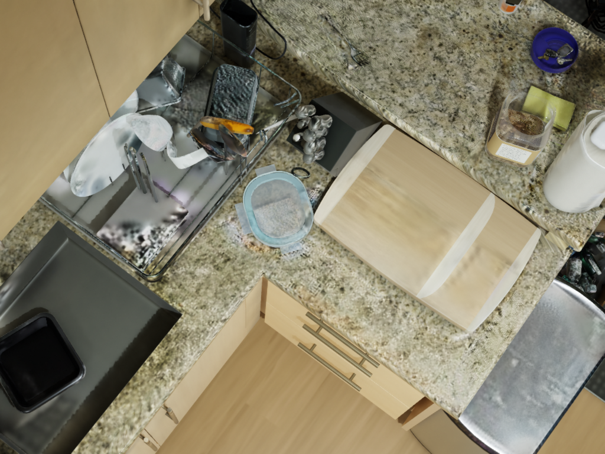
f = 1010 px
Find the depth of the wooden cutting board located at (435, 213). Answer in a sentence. The wooden cutting board located at (435, 213) sits 244cm from the camera.
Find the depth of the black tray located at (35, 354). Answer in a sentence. The black tray located at (35, 354) sits 244cm from the camera.
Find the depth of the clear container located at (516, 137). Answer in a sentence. The clear container located at (516, 137) sits 225cm from the camera.
